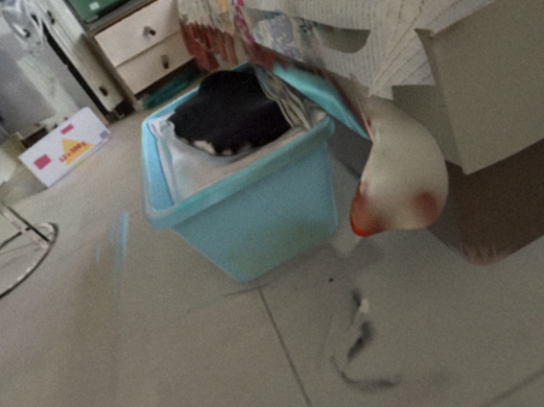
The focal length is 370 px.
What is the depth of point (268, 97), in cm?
76.6
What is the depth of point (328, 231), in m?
0.670
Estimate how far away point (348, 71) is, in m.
0.465
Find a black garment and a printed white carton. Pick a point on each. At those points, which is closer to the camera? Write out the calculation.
Black garment: pixel (243, 117), depth ≈ 69.6 cm
Printed white carton: pixel (65, 142), depth ≈ 162.7 cm
Compare the depths: 69.6 < 162.7
Closer: black garment
